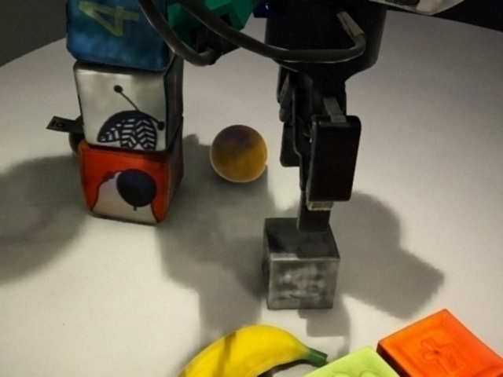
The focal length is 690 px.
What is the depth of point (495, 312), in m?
0.580
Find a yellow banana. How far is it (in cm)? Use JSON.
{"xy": [225, 357], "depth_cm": 48.0}
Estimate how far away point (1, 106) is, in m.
0.813
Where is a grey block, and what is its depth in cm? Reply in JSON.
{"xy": [293, 262], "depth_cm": 54.0}
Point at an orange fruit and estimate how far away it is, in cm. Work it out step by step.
Location: (246, 154)
Edges: (210, 153), (267, 153)
Apparent size = 267 − 210 = 57 px
Real size ≈ 5.9 cm
Distance from the camera = focal length × real size ÷ apparent size = 690 × 5.9 ÷ 57 = 71.4 cm
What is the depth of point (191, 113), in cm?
82.6
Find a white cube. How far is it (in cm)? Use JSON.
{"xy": [152, 113], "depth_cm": 57.7}
